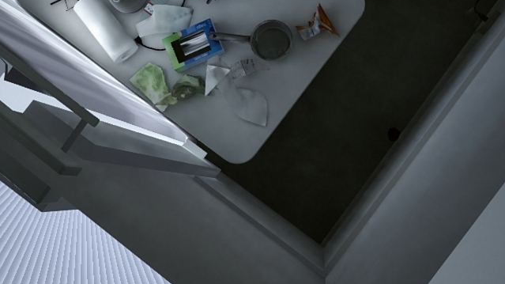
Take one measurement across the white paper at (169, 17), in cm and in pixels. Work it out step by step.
Physical size ≈ 20.7 cm
Edge pixels: (139, 22), (192, 15)
Size in pixels = √((192 - 139)² + (22 - 15)²) = 53 px
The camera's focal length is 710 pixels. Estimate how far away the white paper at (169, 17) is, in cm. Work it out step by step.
Distance = focal length · physical size / size in pixels = 710 · 20.7 / 53 = 277.3 cm
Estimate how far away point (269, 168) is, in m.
3.376
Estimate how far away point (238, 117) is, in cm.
267.6
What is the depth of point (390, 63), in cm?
329.0
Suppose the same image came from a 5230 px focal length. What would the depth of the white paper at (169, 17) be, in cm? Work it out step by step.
Distance = focal length · physical size / size in pixels = 5230 · 20.7 / 53 = 2042.7 cm
